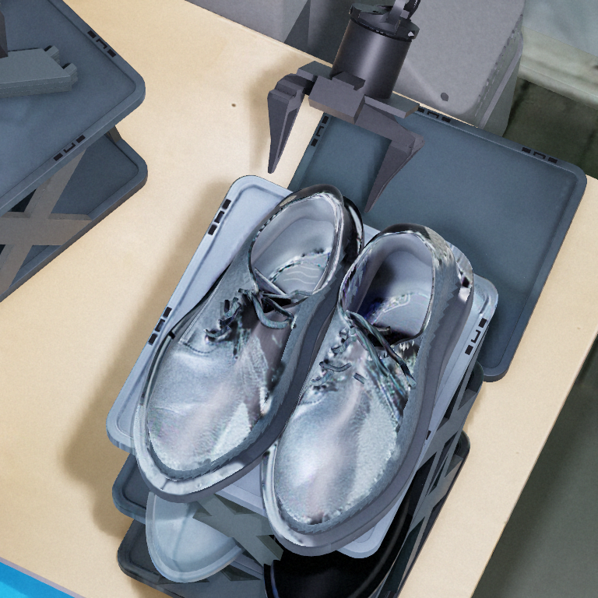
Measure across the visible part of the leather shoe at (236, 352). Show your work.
True span ≈ 28.0 cm
Edges: (169, 502), (311, 186)
Span in the image = √((311 - 169)² + (502 - 186)²) = 346 px
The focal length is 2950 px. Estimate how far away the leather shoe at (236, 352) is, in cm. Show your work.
Depth = focal length × true span / span in the image = 2950 × 28.0 / 346 = 238.7 cm
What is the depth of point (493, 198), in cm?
287.1
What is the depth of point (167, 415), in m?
2.356
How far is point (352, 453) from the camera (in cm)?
233.7
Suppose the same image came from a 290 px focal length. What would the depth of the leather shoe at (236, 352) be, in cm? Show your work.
Depth = focal length × true span / span in the image = 290 × 28.0 / 346 = 23.5 cm
